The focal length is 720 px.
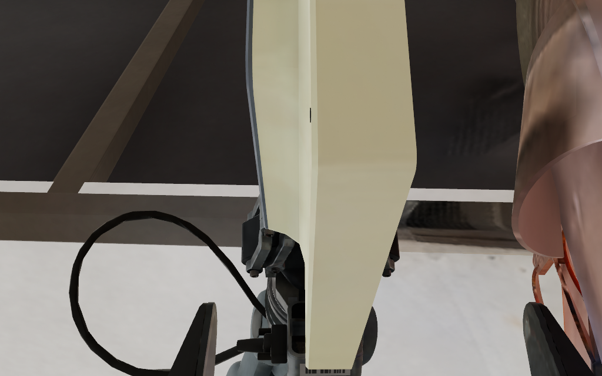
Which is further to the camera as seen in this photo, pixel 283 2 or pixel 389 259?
pixel 389 259

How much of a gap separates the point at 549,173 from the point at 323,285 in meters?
0.14

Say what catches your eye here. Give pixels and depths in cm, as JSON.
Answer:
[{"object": "cream box", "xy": [337, 165], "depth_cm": 13.8}]

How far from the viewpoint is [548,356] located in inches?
4.72

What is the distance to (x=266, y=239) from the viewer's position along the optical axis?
39.1cm

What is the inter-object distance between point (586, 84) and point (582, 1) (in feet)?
0.09

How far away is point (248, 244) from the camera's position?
1.378 ft

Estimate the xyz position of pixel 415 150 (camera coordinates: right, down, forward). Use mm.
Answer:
(22, -7, 138)

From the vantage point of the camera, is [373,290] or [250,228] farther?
[250,228]

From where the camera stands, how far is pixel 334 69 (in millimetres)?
146

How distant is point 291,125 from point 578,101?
0.09 m

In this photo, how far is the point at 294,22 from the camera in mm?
195

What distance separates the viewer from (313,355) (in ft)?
0.95

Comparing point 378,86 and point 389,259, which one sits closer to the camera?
point 378,86

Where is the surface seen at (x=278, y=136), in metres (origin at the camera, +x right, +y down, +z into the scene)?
(-0.007, -0.016, 0.221)

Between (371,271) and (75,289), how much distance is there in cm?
35.2

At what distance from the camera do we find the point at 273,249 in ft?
1.33

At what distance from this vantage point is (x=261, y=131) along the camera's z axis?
221mm
